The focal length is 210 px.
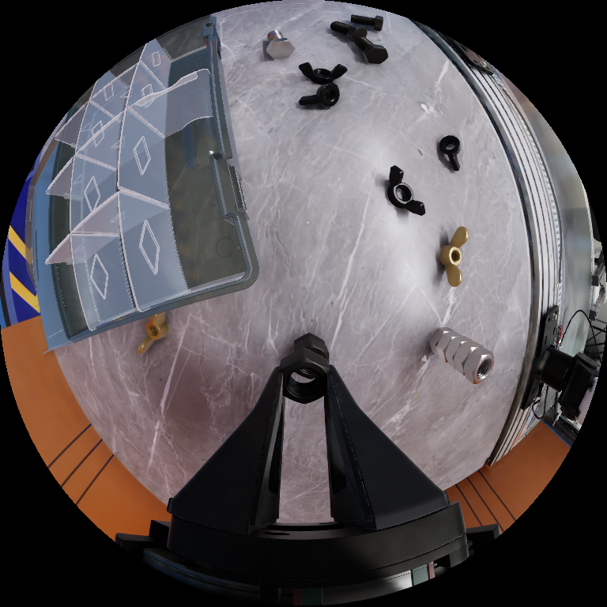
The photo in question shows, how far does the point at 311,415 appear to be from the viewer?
17.2 centimetres

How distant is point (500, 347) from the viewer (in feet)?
0.562

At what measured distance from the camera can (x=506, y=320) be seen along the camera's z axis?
0.164m

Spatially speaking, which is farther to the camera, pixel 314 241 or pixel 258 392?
pixel 258 392

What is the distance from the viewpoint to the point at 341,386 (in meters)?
0.079

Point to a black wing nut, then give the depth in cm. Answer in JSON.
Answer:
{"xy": [303, 66], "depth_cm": 9.2}

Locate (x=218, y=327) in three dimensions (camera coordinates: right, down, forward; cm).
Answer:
(-6.5, 1.9, 15.2)

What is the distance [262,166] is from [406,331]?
17.2cm

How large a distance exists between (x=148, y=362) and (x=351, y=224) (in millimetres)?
214

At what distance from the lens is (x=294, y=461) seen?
186 millimetres

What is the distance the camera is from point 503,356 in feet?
0.574

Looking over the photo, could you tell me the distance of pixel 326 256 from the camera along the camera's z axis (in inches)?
5.68

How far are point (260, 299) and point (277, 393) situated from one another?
85 millimetres

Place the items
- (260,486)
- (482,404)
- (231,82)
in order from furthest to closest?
(482,404)
(231,82)
(260,486)

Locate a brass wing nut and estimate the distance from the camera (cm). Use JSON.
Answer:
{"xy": [158, 325], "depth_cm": 13.8}

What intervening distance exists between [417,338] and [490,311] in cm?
10.3

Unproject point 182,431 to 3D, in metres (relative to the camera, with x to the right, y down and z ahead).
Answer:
(-0.134, 0.141, 0.175)

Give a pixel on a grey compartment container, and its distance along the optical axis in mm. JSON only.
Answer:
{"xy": [167, 143], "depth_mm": 115}

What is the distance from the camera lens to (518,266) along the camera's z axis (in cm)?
15.2

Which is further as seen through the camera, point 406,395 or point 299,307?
point 406,395
